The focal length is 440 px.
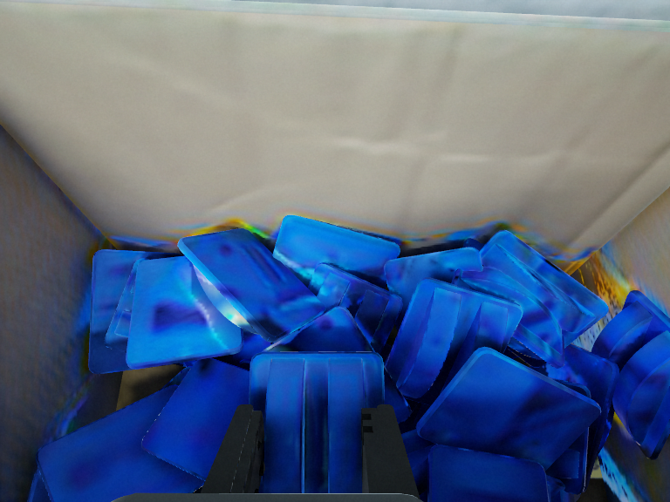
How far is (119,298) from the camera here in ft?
0.51

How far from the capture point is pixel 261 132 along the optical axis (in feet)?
0.37

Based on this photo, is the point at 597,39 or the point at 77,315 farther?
the point at 77,315

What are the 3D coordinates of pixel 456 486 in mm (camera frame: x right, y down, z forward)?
(33, 63, 117)

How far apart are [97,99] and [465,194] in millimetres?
103

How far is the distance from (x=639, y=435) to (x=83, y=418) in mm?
180

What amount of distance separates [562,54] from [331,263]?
0.09 meters

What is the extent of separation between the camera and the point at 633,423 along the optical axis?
0.433ft

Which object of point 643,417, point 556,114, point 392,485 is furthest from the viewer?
point 643,417

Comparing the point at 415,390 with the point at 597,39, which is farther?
the point at 415,390

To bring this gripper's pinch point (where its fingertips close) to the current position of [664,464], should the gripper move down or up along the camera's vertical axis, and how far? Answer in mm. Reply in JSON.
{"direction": "down", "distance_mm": 19}

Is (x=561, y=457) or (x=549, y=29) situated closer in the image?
(x=549, y=29)

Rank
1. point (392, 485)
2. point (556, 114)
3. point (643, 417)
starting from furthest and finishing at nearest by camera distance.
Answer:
1. point (643, 417)
2. point (556, 114)
3. point (392, 485)

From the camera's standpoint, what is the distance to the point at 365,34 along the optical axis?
0.09 meters

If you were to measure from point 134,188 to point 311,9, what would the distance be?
8.3 centimetres

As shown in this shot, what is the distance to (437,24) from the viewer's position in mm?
85

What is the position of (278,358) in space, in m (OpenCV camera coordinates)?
(-0.015, 0.028, 0.113)

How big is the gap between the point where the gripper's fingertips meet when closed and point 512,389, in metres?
0.06

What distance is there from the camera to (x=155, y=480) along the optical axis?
129mm

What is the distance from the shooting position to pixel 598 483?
16.0cm

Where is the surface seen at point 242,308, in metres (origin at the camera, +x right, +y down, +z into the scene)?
(-0.026, 0.016, 0.122)

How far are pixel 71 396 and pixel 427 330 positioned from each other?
0.381 ft

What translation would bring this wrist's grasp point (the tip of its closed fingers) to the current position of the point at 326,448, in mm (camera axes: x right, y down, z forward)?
(3, 6, 5)

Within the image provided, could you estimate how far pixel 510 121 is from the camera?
0.351 feet

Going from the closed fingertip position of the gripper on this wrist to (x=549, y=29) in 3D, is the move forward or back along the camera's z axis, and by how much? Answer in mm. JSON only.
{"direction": "back", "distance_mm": 18}

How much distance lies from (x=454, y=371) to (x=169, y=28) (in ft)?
0.39

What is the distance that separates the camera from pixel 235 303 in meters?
0.12
